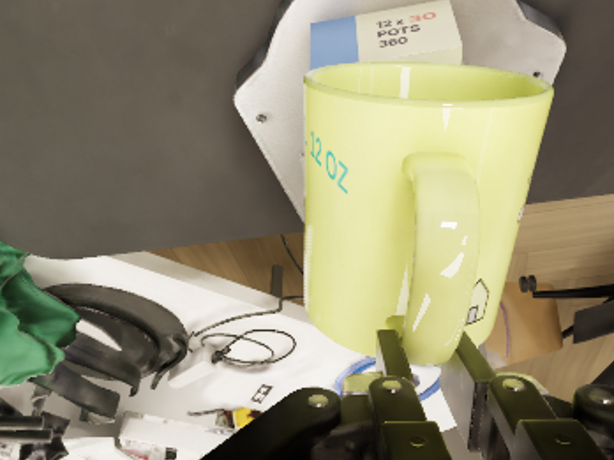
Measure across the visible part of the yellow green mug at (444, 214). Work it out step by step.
True size ≈ 7.7 cm
Edges: (305, 214), (521, 214)
Apparent size = 521 - 305 = 216 px
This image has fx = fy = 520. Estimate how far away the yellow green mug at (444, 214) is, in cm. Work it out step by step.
Depth = focal length × true size / apparent size = 520 × 7.7 / 216 = 18.5 cm
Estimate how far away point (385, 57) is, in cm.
24.4
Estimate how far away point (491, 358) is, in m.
1.774
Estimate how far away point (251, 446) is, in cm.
10.4
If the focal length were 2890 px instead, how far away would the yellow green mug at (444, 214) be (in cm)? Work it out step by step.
Depth = focal length × true size / apparent size = 2890 × 7.7 / 216 = 103.0 cm
